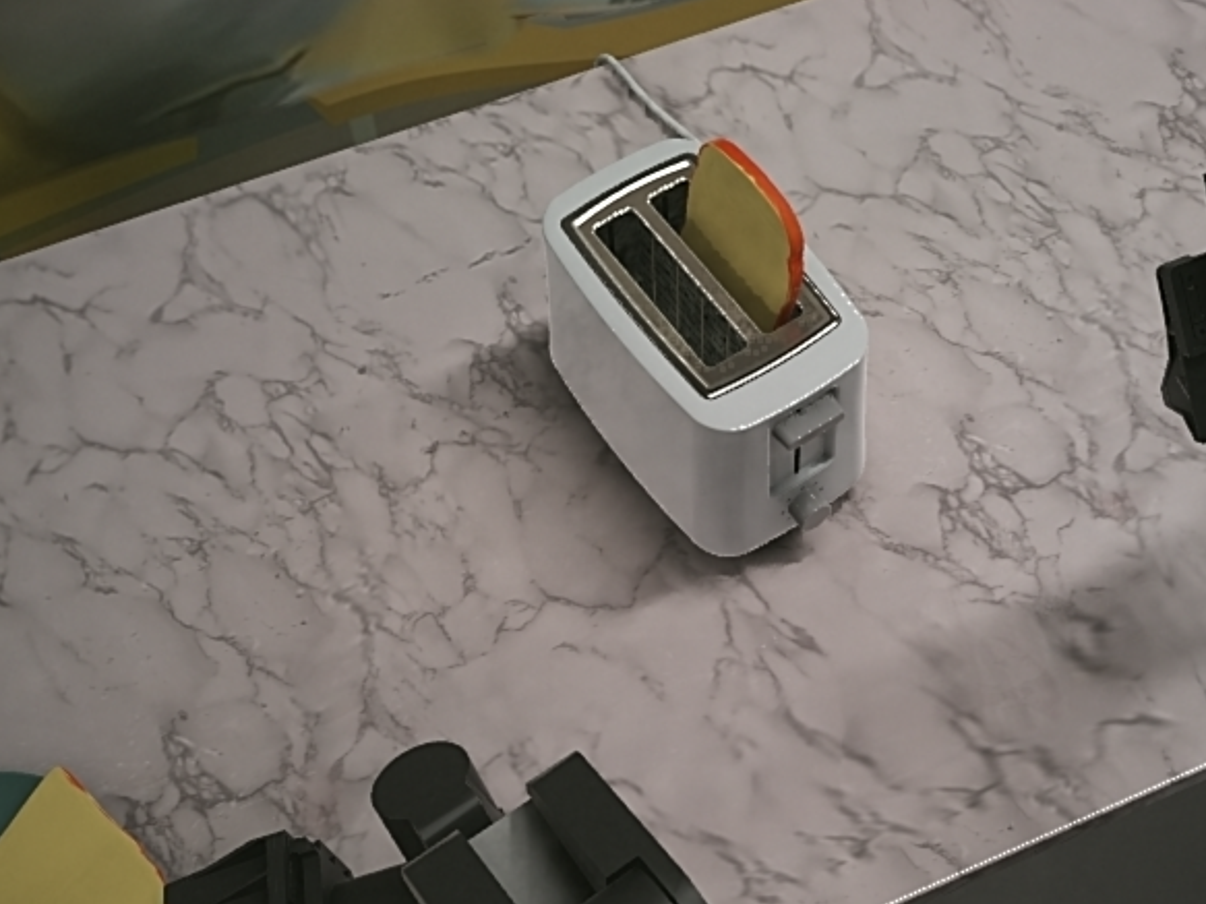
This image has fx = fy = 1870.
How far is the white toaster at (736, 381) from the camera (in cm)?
122.7
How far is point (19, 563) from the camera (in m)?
1.257
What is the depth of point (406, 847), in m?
1.003
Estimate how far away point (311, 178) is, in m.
1.427
